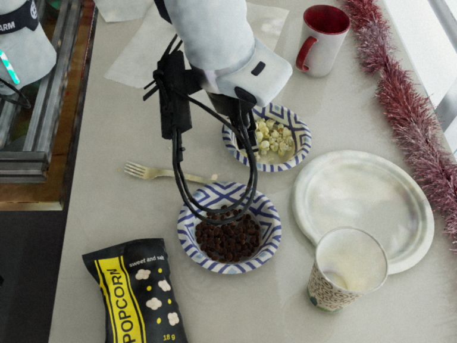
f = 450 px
farther of the cream fork at (149, 172) and the patterned paper cup at (355, 268): The cream fork.
required jaw opening for the white mug at (312, 55): 8.0 centimeters.
camera range to the white mug at (312, 55): 84.7 centimeters.
